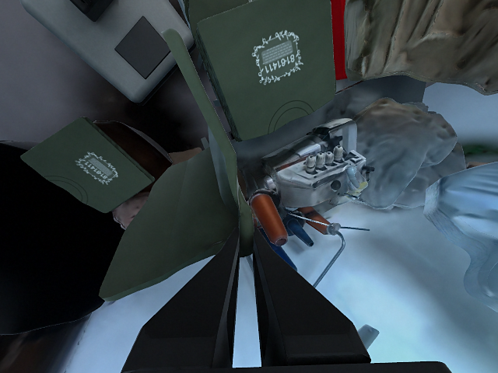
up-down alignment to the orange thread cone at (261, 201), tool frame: Down 19.3 cm.
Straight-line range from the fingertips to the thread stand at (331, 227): 41.4 cm.
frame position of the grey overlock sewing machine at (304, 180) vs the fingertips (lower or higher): Higher.
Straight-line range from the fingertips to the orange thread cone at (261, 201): 40.0 cm.
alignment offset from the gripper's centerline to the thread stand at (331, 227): Right 24.0 cm, down 22.2 cm.
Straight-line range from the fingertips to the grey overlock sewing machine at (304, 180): 36.8 cm.
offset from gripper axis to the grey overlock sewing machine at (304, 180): Right 16.4 cm, down 10.5 cm.
